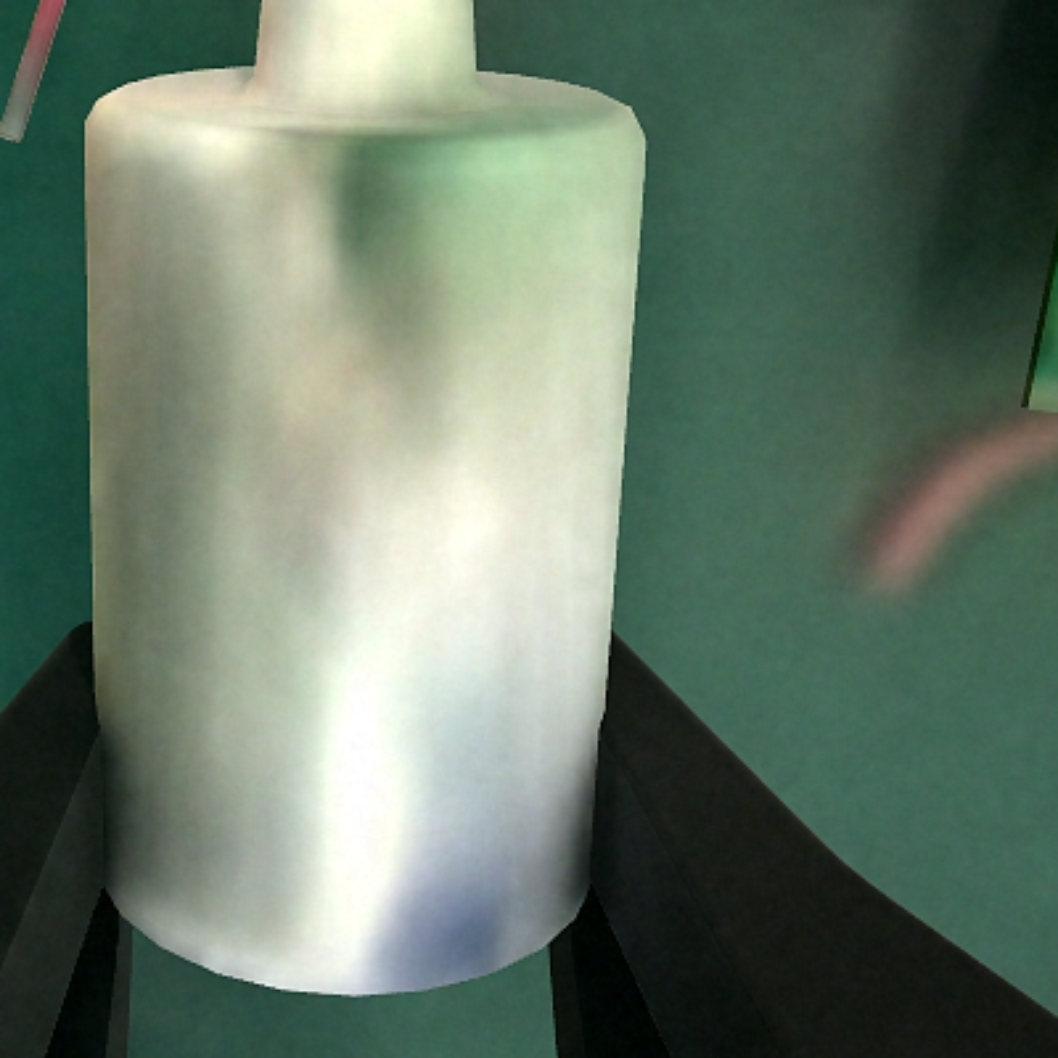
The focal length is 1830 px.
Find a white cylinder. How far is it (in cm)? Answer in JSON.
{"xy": [324, 215], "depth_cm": 7.5}
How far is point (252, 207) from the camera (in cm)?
7.6
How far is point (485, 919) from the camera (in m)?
0.088
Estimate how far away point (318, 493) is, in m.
0.079
